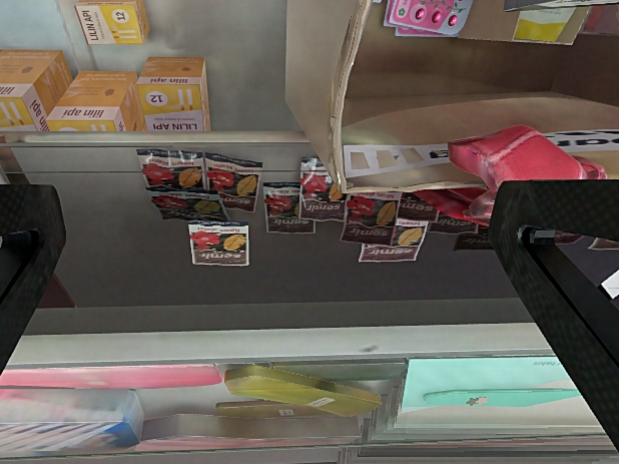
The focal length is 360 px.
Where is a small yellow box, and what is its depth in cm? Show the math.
Position in the image: (120, 24)
Edge pixels: (79, 19), (147, 17)
Size in pixels = √((147 − 79)² + (19 − 17)²) = 68 px
Real size ≈ 9.7 cm
Depth = focal length × real size ÷ size in pixels = 360 × 9.7 ÷ 68 = 51.4 cm
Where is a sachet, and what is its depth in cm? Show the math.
Position in the image: (176, 208)
Edge pixels: (152, 204), (223, 204)
Size in pixels = 223 − 152 = 71 px
Real size ≈ 8.4 cm
Depth = focal length × real size ÷ size in pixels = 360 × 8.4 ÷ 71 = 42.6 cm
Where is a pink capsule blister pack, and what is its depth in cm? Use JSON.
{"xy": [444, 5], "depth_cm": 53.3}
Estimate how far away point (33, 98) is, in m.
0.521
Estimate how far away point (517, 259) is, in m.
0.072
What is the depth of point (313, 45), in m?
0.315
